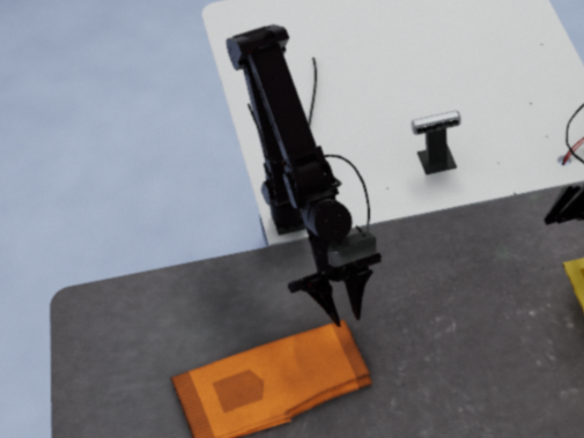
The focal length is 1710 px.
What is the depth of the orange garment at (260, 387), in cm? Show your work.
Real span: about 30.8 cm
Edge pixels: (185, 414), (360, 353)
Apparent span = sqrt((360 - 185)^2 + (414 - 353)^2) = 185 px
Distance = focal length * real span / apparent span = 1710 * 30.8 / 185 = 284.7 cm
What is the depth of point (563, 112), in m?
3.22
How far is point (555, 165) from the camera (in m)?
3.13
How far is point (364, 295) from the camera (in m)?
2.95
